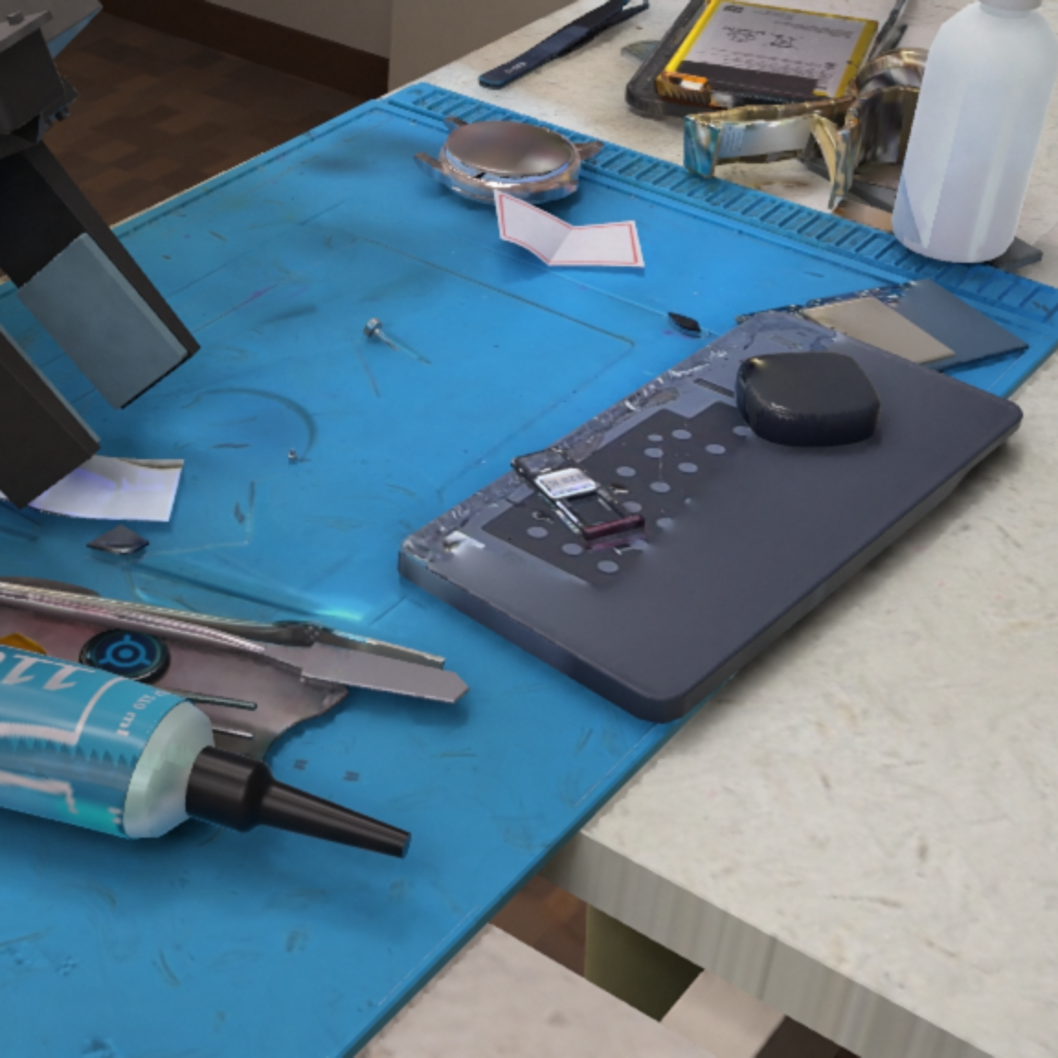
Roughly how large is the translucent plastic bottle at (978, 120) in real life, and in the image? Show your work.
Real size ≈ 7.2 cm
Edges: (943, 260), (1006, 11)
Apparent size = √((1006 - 943)² + (260 - 11)²) = 257 px
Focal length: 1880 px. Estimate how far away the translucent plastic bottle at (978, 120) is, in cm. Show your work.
Distance from the camera = focal length × real size / apparent size = 1880 × 7.2 / 257 = 52.7 cm
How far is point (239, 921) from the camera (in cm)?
34.6
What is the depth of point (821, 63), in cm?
64.4
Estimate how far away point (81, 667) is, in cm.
37.1
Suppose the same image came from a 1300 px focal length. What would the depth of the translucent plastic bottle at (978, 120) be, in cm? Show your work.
Distance from the camera = focal length × real size / apparent size = 1300 × 7.2 / 257 = 36.4 cm
